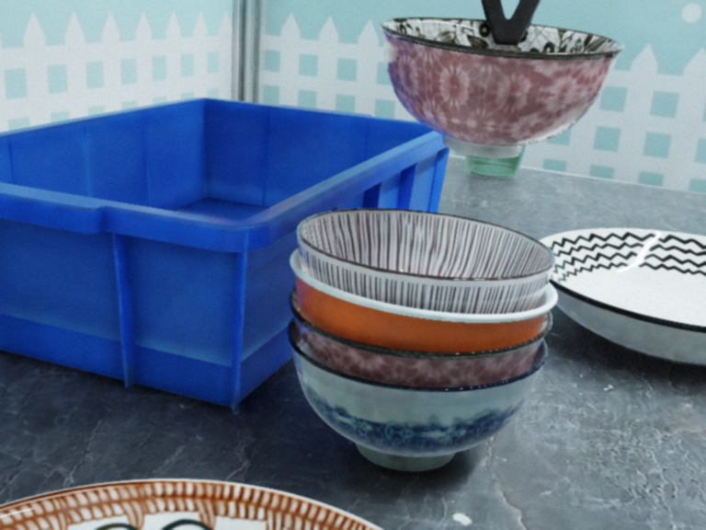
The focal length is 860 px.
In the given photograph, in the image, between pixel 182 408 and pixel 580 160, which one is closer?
pixel 182 408

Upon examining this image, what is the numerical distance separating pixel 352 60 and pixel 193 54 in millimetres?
216

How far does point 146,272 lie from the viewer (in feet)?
1.40

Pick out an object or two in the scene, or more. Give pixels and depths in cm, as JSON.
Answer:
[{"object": "patterned bowl", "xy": [558, 70], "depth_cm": 37.4}]

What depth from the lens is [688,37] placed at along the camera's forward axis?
3.319 feet

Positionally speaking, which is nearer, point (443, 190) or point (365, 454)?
point (365, 454)

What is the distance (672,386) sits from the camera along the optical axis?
492 mm

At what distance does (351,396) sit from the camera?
34.9 cm

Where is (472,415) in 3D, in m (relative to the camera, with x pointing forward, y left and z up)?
(0.350, -0.049, -0.061)

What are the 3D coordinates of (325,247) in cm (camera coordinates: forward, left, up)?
(40.6, 1.3, 0.8)

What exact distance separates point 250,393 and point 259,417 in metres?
0.03

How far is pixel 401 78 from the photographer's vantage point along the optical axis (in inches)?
15.88

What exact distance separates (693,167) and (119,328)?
82.3 cm

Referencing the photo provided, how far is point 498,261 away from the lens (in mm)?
415

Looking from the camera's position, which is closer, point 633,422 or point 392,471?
point 392,471

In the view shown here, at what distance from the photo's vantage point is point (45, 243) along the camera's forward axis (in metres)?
0.45

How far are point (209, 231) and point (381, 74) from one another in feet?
2.74

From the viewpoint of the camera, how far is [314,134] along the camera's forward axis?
0.74m
